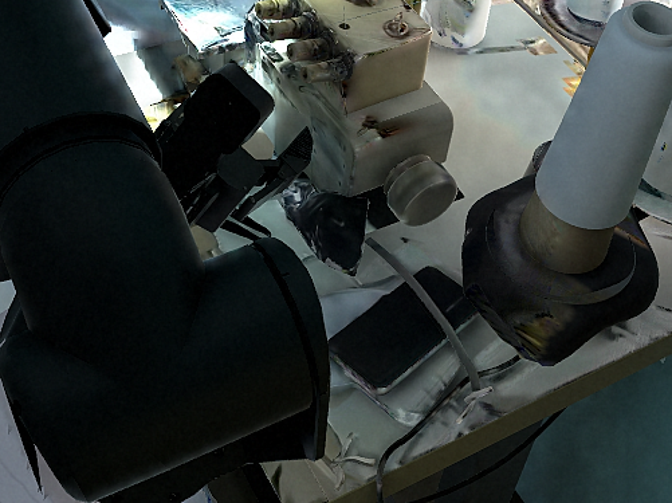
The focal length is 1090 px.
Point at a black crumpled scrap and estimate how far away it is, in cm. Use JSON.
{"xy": [345, 232], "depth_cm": 99.1}
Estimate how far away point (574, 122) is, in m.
0.734
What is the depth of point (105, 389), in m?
0.424
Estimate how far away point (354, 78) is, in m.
0.956
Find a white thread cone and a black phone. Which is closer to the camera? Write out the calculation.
White thread cone: pixel (598, 157), depth ≈ 72.9 cm
Black phone: pixel (408, 334), depth ≈ 91.3 cm
Depths: 72.9 < 91.3
Closer to the camera: white thread cone
